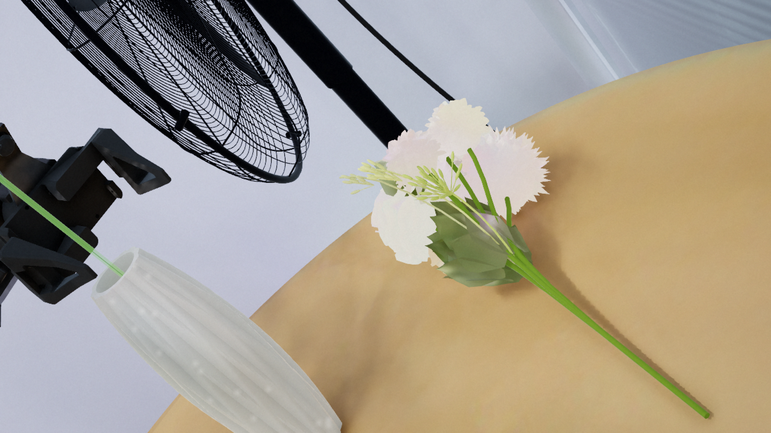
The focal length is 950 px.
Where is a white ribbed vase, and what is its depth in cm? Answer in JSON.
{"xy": [143, 300], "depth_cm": 64.3}
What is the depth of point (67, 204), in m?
0.83
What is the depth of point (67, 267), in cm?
75.2
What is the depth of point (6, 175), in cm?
79.3
